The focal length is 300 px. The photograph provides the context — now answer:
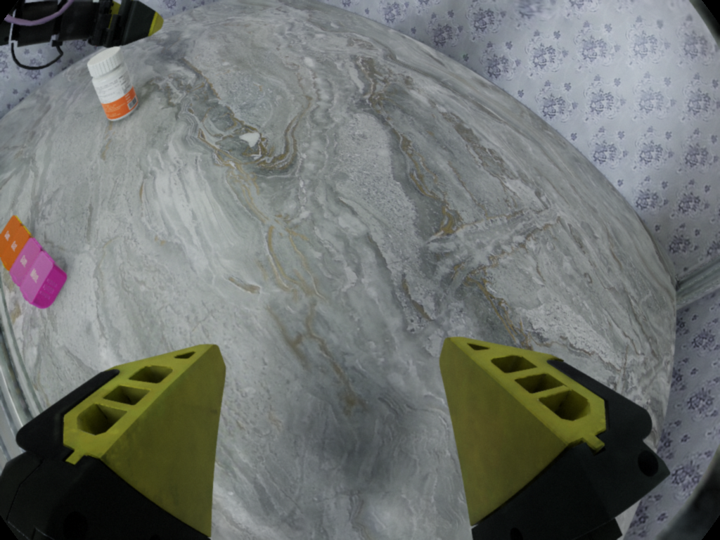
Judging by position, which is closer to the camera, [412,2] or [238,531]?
[238,531]

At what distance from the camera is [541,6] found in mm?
264

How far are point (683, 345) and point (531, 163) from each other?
1.408 feet

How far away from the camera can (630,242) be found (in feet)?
1.034

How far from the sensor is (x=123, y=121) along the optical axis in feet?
0.780

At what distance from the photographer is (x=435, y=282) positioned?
0.220m

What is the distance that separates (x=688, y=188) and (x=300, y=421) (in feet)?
2.024

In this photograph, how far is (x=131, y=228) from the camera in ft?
0.627

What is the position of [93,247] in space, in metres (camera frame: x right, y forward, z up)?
(-0.218, 0.177, 0.019)

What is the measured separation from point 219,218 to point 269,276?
0.064 meters

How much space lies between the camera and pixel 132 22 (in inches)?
7.63

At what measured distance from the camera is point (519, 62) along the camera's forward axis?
1.179 ft

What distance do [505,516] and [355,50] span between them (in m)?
0.507

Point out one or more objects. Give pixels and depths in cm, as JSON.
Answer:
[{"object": "white pill bottle", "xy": [114, 86], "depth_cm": 19.8}, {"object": "white bottle cap", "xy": [103, 64], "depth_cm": 17.0}]

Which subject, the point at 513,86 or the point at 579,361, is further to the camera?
the point at 513,86

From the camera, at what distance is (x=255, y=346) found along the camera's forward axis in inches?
6.96

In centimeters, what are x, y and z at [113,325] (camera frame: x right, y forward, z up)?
(-17.3, 15.9, -3.9)

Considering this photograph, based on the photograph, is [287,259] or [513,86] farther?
[513,86]
